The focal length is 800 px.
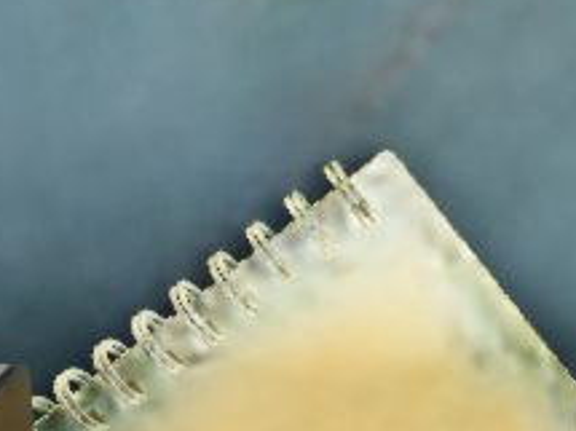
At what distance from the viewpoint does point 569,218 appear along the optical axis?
0.155 metres

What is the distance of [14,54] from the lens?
0.490ft

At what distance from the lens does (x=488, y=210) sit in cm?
15.5

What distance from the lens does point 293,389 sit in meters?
0.151

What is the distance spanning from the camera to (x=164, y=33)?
14.9cm

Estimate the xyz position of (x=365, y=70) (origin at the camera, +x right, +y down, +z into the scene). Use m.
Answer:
(0.014, -0.027, 0.150)

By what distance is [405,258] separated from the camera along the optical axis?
146 millimetres

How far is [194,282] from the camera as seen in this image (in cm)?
15.8

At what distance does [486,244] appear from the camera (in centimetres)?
15.6

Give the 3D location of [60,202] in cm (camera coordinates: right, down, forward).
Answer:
(-4.4, -0.3, 15.5)

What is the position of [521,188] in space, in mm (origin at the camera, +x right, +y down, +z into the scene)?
(45, -5, 154)

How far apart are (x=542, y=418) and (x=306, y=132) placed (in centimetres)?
7.0

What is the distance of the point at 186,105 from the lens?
0.496ft
